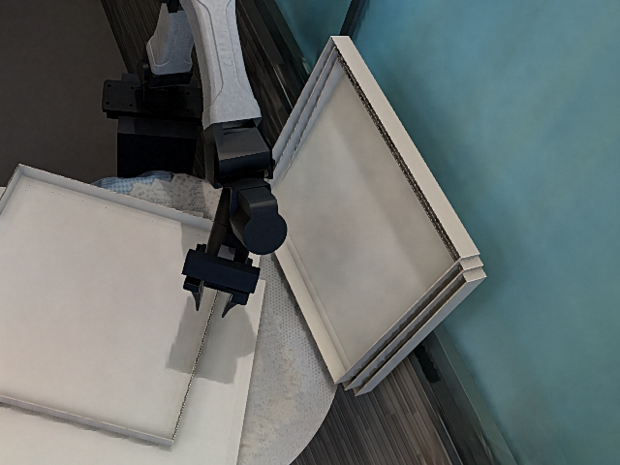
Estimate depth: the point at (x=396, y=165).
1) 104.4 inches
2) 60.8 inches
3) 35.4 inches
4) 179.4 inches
3

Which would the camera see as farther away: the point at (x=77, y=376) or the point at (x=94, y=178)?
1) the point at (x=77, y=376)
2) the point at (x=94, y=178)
2

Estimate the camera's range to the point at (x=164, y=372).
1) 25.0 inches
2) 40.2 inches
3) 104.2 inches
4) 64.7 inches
2

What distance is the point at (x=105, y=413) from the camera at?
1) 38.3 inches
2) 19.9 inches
1

